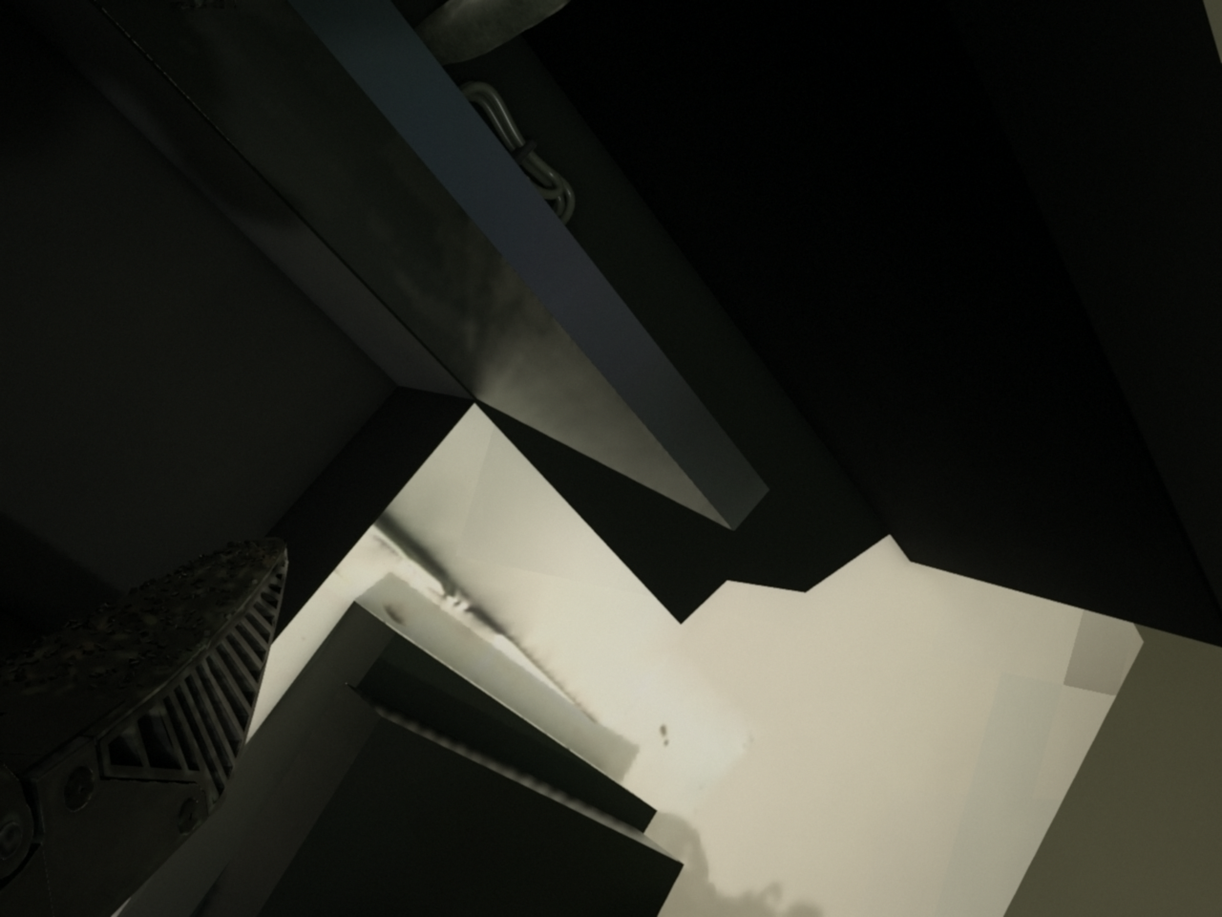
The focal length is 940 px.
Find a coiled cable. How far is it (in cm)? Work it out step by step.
Location: (519, 156)
Edges: (471, 81), (572, 212)
Size in the image = sqrt((572 - 471)**2 + (212 - 81)**2) = 165 px
Actual size ~ 10.8 cm
Depth = focal length * actual size / size in the image = 940 * 10.8 / 165 = 61.5 cm
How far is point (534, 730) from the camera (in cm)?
62.2
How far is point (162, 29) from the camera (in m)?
0.341
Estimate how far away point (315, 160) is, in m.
0.332
